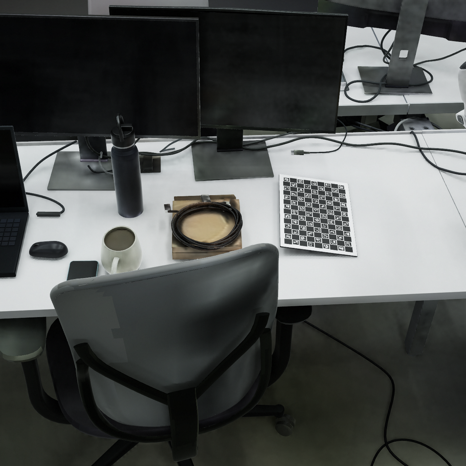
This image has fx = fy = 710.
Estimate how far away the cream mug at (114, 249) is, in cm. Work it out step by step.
True size ≈ 9.8 cm
Edge pixels: (100, 252), (140, 245)
Size in pixels = √((140 − 100)² + (252 − 245)²) = 41 px
Depth = focal length × true size / size in pixels = 710 × 9.8 / 41 = 169.7 cm
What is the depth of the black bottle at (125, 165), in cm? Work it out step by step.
True size ≈ 7.1 cm
Edge pixels: (112, 166), (139, 164)
Size in pixels = √((139 − 112)² + (166 − 164)²) = 27 px
Depth = focal length × true size / size in pixels = 710 × 7.1 / 27 = 186.7 cm
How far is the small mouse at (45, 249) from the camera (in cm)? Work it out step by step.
True size ≈ 9.6 cm
Edge pixels: (29, 249), (68, 249)
Size in pixels = 68 − 29 = 39 px
Depth = focal length × true size / size in pixels = 710 × 9.6 / 39 = 174.8 cm
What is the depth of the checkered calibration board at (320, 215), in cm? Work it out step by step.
True size ≈ 20.2 cm
Edge pixels: (279, 210), (352, 220)
Size in pixels = √((352 − 279)² + (220 − 210)²) = 74 px
Depth = focal length × true size / size in pixels = 710 × 20.2 / 74 = 193.8 cm
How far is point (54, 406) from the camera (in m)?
1.915
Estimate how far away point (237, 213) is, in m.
1.841
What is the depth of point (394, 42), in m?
2.307
